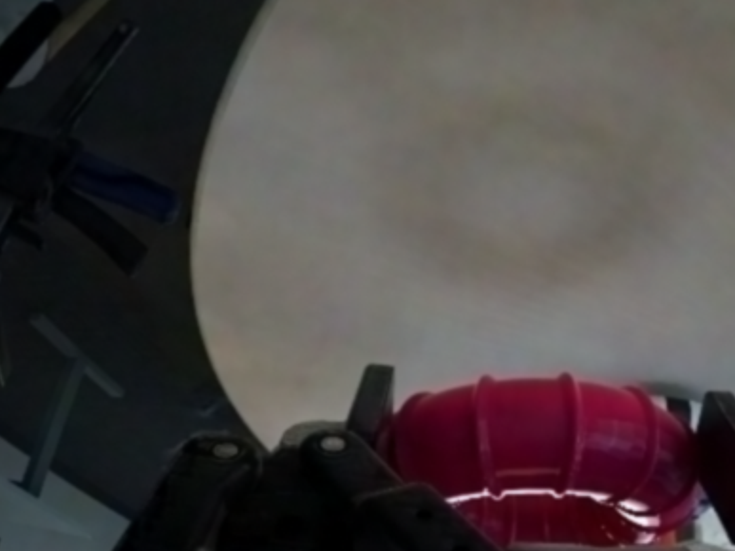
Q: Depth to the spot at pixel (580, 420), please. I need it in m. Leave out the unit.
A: 0.14
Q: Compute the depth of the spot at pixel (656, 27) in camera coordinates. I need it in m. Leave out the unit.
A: 0.17
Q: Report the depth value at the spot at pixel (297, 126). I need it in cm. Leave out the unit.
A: 22
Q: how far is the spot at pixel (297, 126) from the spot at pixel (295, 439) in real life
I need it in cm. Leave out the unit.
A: 13
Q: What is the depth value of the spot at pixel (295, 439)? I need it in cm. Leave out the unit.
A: 13
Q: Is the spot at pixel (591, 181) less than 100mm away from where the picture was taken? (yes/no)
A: no
